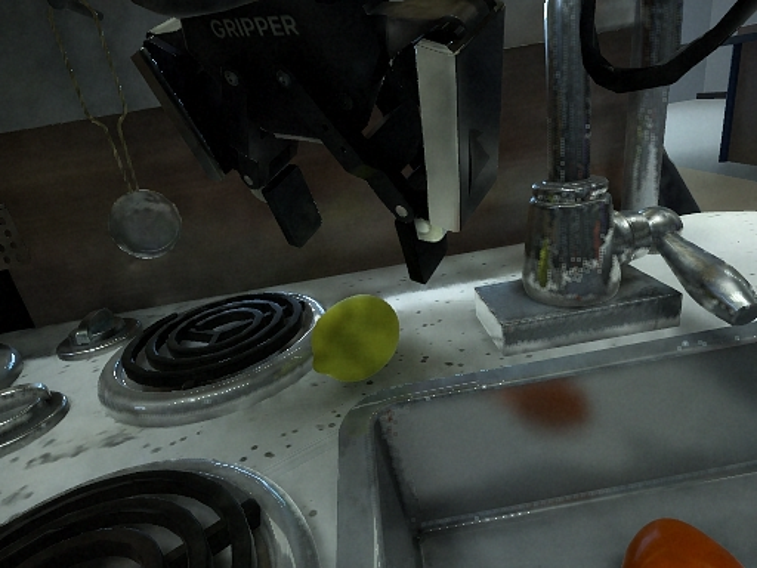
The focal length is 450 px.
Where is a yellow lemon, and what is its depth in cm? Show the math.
Location: (348, 333)
Opposite edges: (312, 337), (398, 337)
Size in pixels = 398 − 312 = 86 px
Actual size ≈ 4.2 cm
Distance = focal length × actual size / size in pixels = 450 × 4.2 / 86 = 22.0 cm
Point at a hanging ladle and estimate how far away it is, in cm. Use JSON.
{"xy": [144, 210], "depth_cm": 29.0}
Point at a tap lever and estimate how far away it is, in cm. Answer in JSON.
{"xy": [722, 296], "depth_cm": 19.1}
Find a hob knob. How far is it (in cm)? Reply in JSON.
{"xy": [99, 326], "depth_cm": 31.5}
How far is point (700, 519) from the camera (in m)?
0.20
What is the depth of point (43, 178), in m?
0.33
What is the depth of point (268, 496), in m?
0.15
